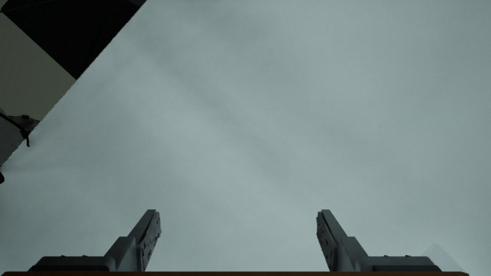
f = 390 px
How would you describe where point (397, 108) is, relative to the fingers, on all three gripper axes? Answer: 0.185 m to the right; 0.019 m up; 0.267 m forward
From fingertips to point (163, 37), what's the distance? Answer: 0.298 m
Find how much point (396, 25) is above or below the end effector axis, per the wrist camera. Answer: 0.115 m up
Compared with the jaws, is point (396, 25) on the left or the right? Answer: Right
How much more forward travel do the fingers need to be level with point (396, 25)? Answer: 0.273 m
